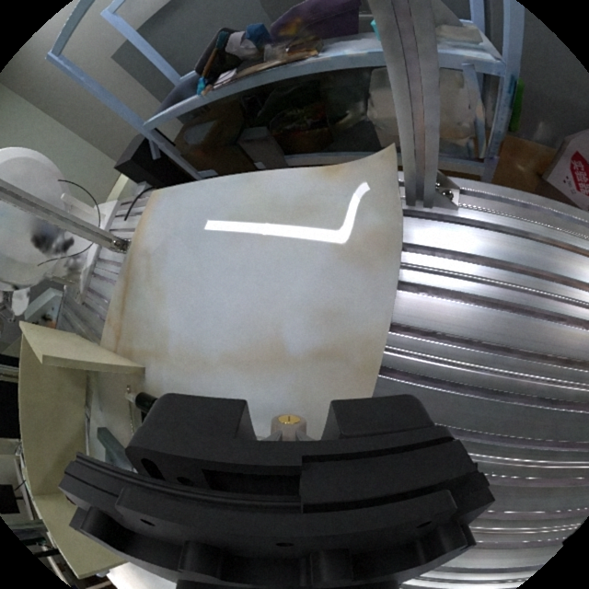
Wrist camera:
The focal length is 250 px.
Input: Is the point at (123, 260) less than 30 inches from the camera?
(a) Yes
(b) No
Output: a
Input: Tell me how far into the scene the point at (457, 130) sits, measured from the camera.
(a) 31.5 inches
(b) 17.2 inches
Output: a
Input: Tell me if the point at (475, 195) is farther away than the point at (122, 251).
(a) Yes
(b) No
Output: b
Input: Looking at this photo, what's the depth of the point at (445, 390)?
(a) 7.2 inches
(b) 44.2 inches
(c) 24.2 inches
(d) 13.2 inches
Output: a
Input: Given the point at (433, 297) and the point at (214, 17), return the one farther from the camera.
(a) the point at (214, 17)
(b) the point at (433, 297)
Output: a
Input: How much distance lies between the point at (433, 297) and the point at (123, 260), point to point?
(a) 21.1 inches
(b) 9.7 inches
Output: a
